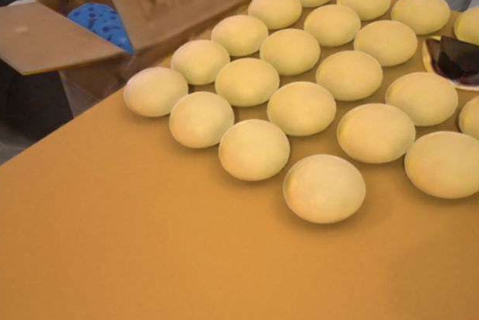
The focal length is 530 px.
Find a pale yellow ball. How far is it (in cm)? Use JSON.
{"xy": [312, 199], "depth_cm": 31.5}
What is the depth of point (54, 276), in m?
0.32
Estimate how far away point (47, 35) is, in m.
0.57
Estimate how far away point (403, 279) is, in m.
0.29
